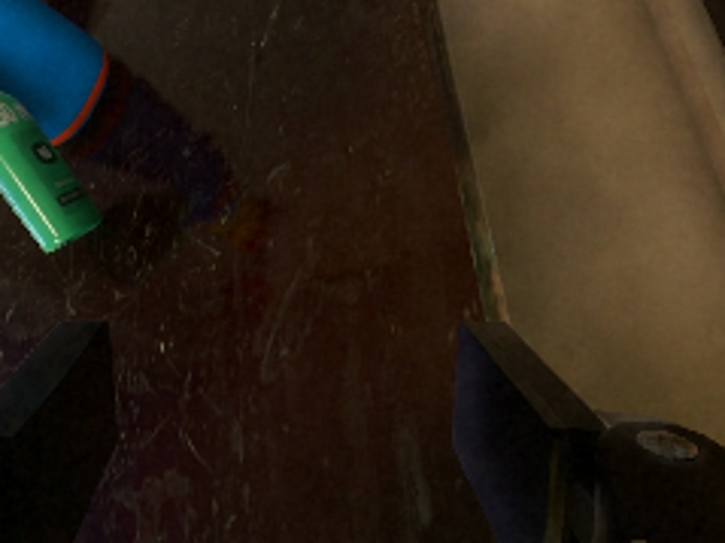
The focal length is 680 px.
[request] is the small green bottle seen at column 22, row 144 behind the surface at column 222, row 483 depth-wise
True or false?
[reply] true
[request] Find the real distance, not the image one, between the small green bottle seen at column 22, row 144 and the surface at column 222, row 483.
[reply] 18.4 centimeters
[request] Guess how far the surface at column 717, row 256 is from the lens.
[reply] 31.9 centimeters
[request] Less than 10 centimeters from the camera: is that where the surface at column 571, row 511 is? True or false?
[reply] true
